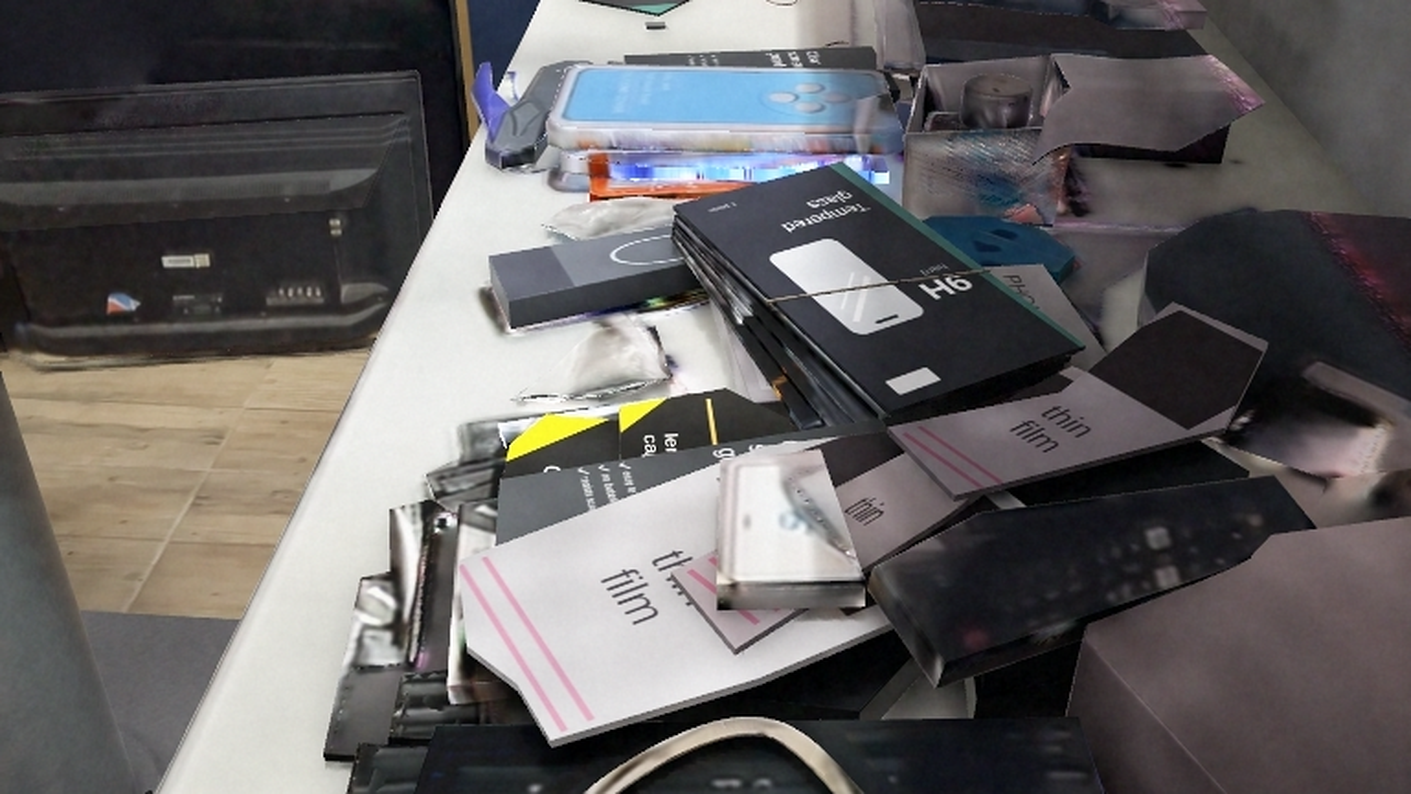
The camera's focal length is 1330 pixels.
From this photo, how wide is the small white box at <787, 495> (mm)?
41mm
Judging from the image, how far is the small white box at <787, 495> from the dark grey box at <564, 280> (mm)?
231mm
The small white box at <787, 495> or the dark grey box at <564, 280>: which one is farther away from the camera?
The dark grey box
